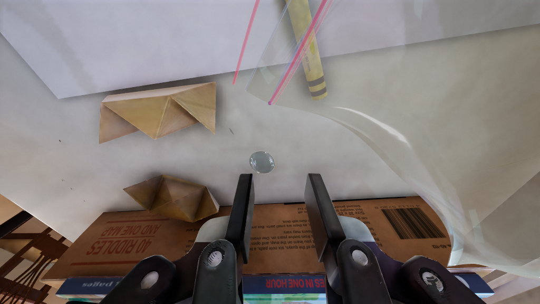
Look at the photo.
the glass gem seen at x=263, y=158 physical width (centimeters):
2
